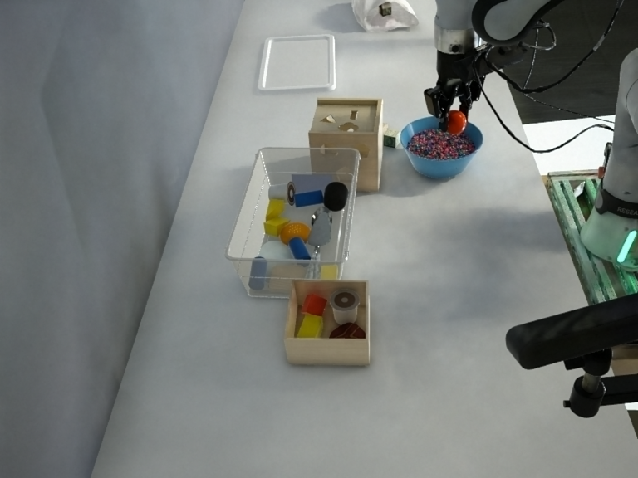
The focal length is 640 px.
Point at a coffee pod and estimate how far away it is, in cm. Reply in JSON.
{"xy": [347, 304], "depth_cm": 106.0}
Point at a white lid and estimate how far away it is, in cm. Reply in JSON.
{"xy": [300, 68], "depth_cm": 179.5}
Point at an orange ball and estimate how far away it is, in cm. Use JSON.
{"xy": [454, 121], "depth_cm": 131.0}
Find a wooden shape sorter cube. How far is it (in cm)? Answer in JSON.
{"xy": [329, 130], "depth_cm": 130.9}
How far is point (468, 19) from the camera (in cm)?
115.2
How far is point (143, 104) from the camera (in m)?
1.16
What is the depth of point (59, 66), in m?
0.84
